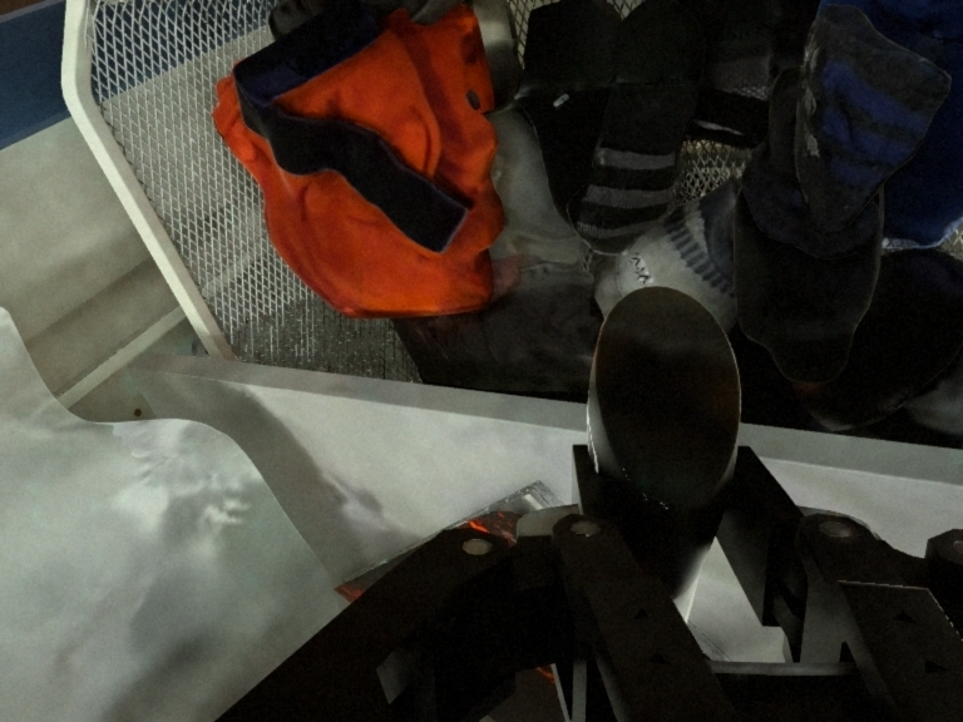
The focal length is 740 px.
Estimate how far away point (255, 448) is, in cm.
41.1
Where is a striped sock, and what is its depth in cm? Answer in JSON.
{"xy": [636, 102], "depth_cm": 33.2}
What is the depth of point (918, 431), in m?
0.39
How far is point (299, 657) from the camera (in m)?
0.09
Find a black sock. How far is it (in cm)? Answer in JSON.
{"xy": [568, 104], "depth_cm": 34.9}
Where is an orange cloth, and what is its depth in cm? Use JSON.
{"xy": [339, 144], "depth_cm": 37.6}
